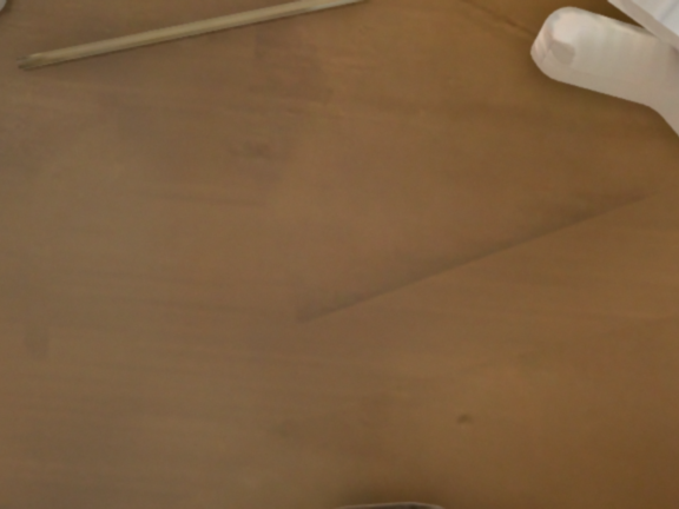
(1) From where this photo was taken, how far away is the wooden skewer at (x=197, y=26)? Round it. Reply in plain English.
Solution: Close to 0.26 metres.
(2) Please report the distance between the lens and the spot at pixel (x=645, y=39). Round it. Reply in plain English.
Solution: 0.24 metres or so.
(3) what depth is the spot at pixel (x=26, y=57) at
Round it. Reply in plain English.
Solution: Somewhere near 0.26 metres.
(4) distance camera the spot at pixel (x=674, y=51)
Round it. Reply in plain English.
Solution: The depth is 0.24 metres.
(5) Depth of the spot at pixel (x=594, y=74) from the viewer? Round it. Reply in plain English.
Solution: That's 0.25 metres.
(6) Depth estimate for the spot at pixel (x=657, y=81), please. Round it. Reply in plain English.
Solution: Depth: 0.24 metres.
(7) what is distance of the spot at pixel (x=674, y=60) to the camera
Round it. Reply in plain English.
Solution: 0.24 metres or so.
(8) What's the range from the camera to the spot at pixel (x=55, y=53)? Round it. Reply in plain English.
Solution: Approximately 0.26 metres.
